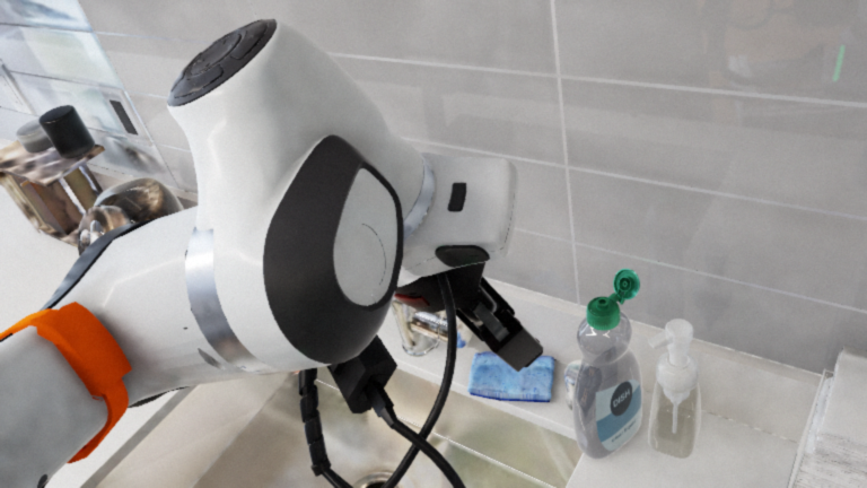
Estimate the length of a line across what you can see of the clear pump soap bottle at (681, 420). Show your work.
True size ≈ 5.8 cm
Opposite edges: (650, 417), (700, 422)
Apparent size = √((700 − 650)² + (422 − 417)²) = 50 px
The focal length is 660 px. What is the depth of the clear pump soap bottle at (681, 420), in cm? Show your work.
Distance from the camera = focal length × true size ÷ apparent size = 660 × 5.8 ÷ 50 = 76.6 cm
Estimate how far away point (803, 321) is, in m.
0.639
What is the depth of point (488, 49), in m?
0.642
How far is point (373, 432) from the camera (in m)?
1.053
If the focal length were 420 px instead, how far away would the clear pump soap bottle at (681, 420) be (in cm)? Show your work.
Distance from the camera = focal length × true size ÷ apparent size = 420 × 5.8 ÷ 50 = 48.7 cm
